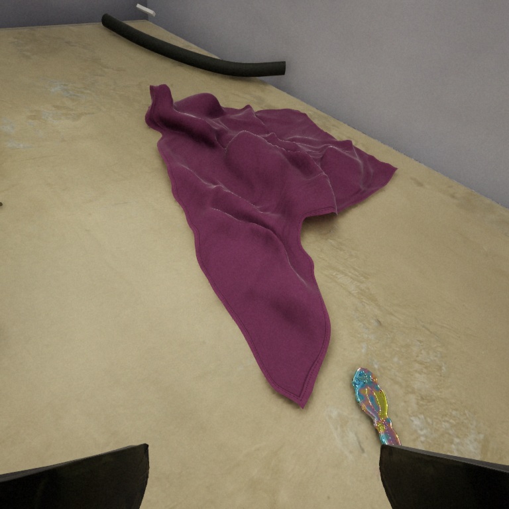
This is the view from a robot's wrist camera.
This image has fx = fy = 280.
wrist cam up-down from the tool axis to the purple napkin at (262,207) - 52mm up.
the iridescent rainbow spoon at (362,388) lateral offset from jaws - 79mm to the right.
the spot at (419,343) from gripper fingertips - 222mm.
the purple napkin observed depth - 320mm.
the spot at (480,294) offset left or right of the gripper - 245mm to the right.
offset from gripper axis to the spot at (268,154) - 14mm to the right / 113mm up.
the iridescent rainbow spoon forward distance from tips along the gripper's axis - 112mm.
